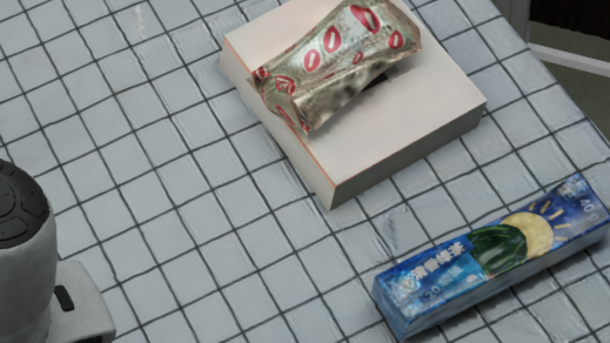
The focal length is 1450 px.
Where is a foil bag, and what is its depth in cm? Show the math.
Position in the image: (349, 37)
Edge pixels: (272, 113), (400, 10)
Size in the image = √((400 - 272)² + (113 - 10)²) = 164 px
Real size ≈ 15.6 cm
Depth = focal length × real size / size in the image = 1450 × 15.6 / 164 = 137.9 cm
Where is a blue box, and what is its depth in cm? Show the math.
Position in the image: (469, 277)
Edge pixels: (382, 311), (601, 201)
Size in the image = √((601 - 382)² + (311 - 201)²) = 245 px
Real size ≈ 21.3 cm
Depth = focal length × real size / size in the image = 1450 × 21.3 / 245 = 126.1 cm
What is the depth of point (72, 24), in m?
1.459
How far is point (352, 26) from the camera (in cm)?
133.9
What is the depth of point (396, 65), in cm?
135.5
